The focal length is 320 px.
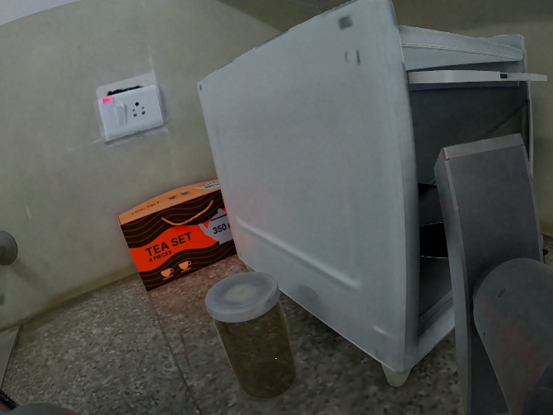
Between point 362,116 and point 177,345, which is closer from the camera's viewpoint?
point 362,116

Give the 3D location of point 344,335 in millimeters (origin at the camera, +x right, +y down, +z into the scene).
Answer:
(70, 131, 308)

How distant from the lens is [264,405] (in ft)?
0.944

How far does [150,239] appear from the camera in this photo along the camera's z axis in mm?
554

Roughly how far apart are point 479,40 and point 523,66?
0.463ft

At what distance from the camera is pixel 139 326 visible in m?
0.460

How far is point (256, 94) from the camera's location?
307mm

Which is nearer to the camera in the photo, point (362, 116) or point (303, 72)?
point (362, 116)

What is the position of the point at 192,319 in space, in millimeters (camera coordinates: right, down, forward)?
(-129, 170, 459)

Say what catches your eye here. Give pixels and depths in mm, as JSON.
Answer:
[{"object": "jar", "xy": [270, 371], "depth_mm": 279}, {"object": "orange box", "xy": [142, 230], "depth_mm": 544}, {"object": "wall socket", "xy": [145, 105], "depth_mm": 586}]

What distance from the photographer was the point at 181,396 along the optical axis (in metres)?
0.313

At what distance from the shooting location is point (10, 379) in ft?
1.120

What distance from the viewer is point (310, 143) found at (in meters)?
0.262

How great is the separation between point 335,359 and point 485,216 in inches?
10.44

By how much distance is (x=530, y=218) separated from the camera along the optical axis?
0.394 ft

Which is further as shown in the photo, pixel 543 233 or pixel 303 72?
pixel 543 233

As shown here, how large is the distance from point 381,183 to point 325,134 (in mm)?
63

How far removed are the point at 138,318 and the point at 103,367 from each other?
4.66 inches
